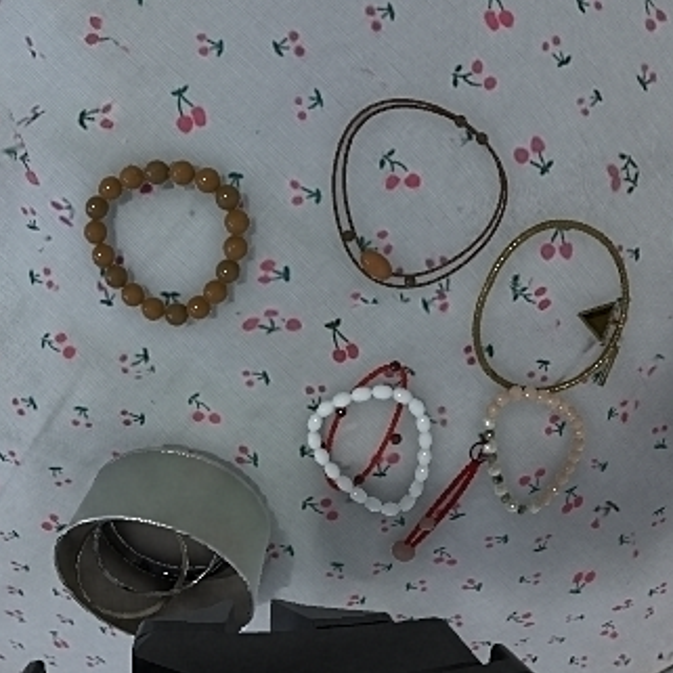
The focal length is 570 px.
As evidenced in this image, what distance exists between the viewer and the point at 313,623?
118 mm

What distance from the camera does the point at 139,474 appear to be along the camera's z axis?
0.804 feet

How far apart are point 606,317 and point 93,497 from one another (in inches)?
9.56

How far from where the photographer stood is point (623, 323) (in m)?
0.23

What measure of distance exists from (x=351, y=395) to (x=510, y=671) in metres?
0.17

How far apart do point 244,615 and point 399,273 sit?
0.18m

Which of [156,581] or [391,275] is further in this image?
[156,581]

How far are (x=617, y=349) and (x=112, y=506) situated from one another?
0.23m

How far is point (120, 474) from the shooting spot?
0.813 ft

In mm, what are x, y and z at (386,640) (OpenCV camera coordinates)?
(13, 65, 111)

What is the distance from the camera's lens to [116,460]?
265mm

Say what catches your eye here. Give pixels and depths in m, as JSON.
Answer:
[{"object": "red cord bracelet", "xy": [403, 550], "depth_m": 0.282}, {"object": "brown cord jewelry", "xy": [370, 265], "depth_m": 0.226}, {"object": "amber bead bracelet", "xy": [231, 244], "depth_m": 0.219}, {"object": "thin gold bracelet", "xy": [596, 315], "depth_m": 0.230}, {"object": "white oval bead bracelet", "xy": [321, 453], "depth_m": 0.264}]

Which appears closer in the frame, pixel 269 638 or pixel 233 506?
pixel 269 638

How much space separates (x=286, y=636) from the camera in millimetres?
111

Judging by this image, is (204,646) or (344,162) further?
(344,162)

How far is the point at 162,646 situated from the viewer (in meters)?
0.10

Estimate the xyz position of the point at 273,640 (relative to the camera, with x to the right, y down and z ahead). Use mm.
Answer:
(-11, 65, 110)

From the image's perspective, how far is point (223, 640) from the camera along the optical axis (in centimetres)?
10.8
